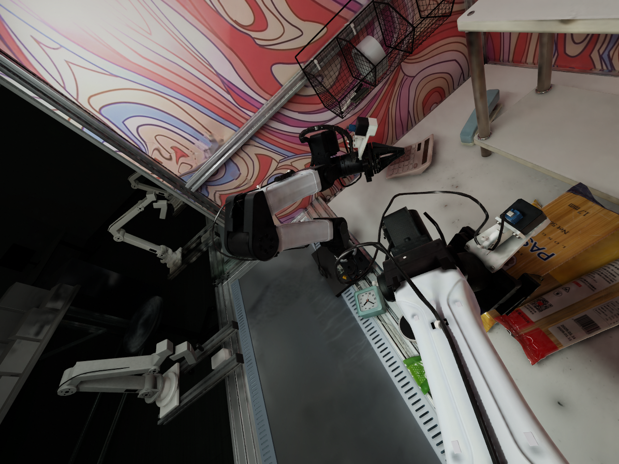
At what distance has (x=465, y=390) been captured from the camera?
140 mm

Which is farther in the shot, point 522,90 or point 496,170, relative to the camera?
point 522,90

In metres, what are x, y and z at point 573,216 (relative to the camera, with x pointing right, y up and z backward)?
(0.395, 0.024, -0.370)

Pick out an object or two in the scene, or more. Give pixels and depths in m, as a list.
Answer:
- red pasta bag [569,314]: 0.406 m
- black wire basket [407,21]: 0.568 m
- pink desk calculator [405,163]: 0.776 m
- light teal alarm clock [375,300]: 0.606 m

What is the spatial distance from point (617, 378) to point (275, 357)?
2.212ft

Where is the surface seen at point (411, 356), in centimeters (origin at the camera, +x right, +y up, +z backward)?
(21.9, -26.6, -52.8)

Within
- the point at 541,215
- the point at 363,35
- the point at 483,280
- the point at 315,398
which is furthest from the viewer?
the point at 363,35

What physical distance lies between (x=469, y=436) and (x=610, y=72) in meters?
0.947

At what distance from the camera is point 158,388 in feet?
2.554

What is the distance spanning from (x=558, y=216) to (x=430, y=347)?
0.374 m

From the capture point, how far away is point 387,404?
0.511 meters

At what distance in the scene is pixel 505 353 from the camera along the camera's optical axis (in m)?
0.446

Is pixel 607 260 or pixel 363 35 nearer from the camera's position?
pixel 607 260

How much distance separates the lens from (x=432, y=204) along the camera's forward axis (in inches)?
26.65

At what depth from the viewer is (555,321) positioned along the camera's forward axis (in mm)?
410

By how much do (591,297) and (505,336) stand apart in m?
0.142

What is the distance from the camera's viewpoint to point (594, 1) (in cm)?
30.1

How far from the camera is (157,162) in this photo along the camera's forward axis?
2.268ft
